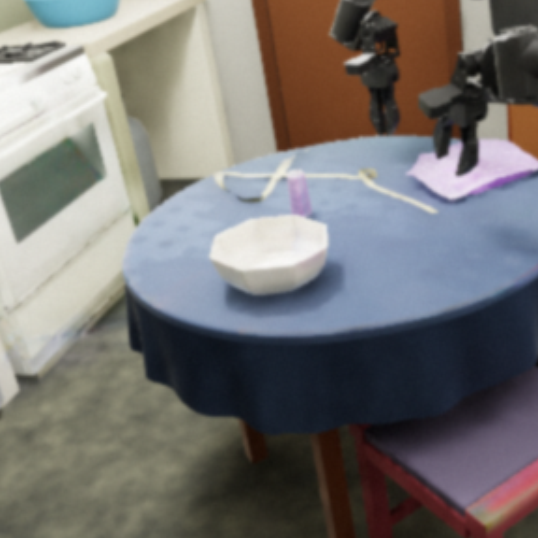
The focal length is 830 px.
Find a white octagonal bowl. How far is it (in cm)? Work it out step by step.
Position in the image: (236, 258)
Opposite edges: (211, 261), (326, 249)
Size in the image = sqrt((326 - 211)**2 + (261 - 249)**2) = 116 px
Physical size ~ 21.8 cm
Distance from the camera = focal length * physical size / size in the image = 830 * 21.8 / 116 = 156.0 cm
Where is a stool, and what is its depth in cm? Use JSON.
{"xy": [471, 482], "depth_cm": 147.9}
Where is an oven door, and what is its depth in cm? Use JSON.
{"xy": [25, 197], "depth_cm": 268.1}
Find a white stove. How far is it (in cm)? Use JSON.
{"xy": [79, 269], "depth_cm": 296.9}
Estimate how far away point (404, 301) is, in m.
1.517
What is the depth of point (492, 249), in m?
1.661
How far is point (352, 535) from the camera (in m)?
1.868
